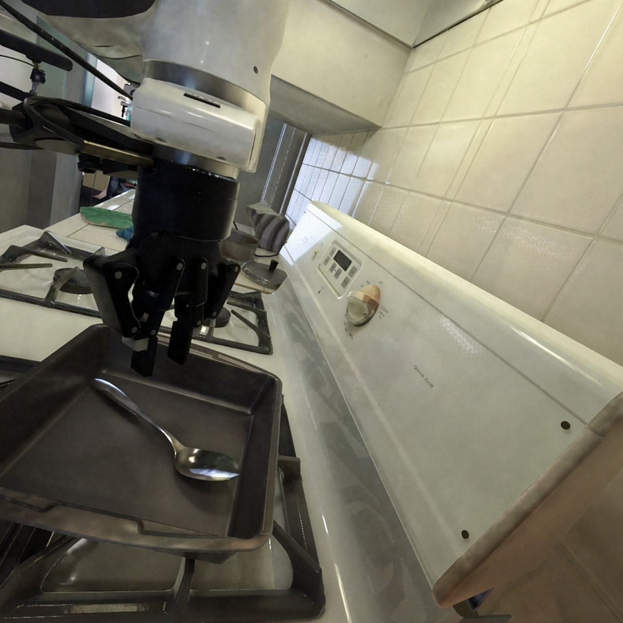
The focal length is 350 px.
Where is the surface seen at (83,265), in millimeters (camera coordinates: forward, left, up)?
(238, 153, 31)

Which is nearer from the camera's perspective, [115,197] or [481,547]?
[481,547]

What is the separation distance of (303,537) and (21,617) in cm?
20.4

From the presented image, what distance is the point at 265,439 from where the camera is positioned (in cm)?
33.3

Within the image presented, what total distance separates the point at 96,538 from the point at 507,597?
325 mm

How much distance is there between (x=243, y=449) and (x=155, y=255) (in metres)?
0.216

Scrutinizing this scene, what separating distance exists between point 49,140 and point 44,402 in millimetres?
211

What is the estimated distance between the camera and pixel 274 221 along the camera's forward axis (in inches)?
50.01

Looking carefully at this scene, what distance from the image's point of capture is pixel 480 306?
271 mm

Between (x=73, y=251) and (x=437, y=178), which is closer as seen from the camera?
(x=437, y=178)

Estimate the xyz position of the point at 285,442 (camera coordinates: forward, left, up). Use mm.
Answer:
(431, 31, -160)

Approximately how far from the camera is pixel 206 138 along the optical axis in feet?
0.623

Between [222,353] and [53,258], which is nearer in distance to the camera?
[222,353]

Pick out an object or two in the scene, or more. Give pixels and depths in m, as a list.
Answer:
- oven temperature dial (369, 296): 0.388 m
- green cloth (106, 219): 0.946 m
- utensil (194, 464): 0.323 m
- silver pot lid (252, 269): 0.952 m
- burner grate (6, 262): 0.580 m
- striped cover (274, 225): 1.277 m

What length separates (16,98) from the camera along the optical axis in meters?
0.902

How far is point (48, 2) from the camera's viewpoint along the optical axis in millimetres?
208

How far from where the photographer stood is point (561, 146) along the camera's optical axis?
0.356 m

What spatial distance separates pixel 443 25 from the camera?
64.2 cm
